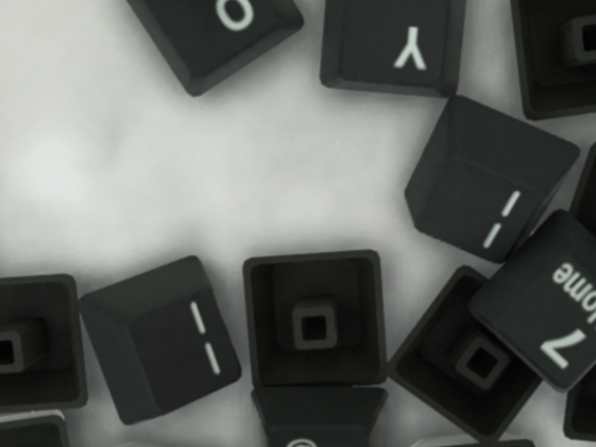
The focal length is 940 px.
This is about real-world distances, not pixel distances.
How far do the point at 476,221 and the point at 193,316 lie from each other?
39mm

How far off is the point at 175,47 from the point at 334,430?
0.172ft

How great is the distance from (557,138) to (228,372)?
0.174 ft

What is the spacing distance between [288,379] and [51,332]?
35 millimetres

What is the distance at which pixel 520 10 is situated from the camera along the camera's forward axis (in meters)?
0.122

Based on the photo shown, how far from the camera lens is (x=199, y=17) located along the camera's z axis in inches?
4.72

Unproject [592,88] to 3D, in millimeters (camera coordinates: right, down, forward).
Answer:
(39, -18, 125)

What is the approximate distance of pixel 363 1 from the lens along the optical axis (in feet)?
0.388

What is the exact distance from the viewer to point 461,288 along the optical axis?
0.130 meters

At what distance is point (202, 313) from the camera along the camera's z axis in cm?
12.6

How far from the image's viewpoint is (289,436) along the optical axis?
0.395 ft

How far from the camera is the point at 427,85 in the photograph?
0.119 meters

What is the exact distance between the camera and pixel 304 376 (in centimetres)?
12.8

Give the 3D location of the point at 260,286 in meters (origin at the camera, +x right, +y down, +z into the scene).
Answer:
(-0.005, 0.009, 0.129)

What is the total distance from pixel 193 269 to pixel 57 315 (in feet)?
0.069

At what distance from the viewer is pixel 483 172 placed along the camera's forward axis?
0.384 ft

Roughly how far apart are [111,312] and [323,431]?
3.1 cm

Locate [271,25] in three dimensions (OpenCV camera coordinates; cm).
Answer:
(-0.3, -2.5, 11.9)
